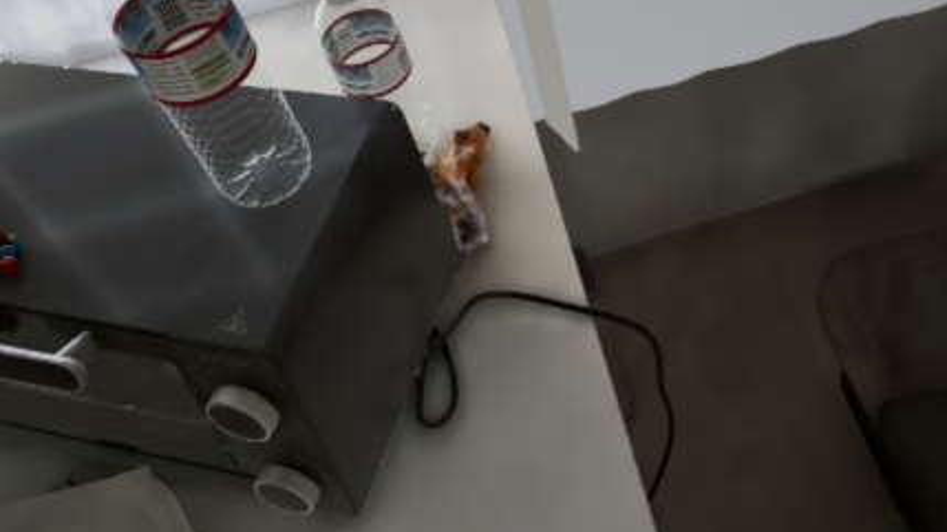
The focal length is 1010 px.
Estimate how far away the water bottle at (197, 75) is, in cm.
55.3
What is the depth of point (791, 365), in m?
1.564
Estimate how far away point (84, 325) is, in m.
0.612
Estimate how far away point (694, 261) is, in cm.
170.1
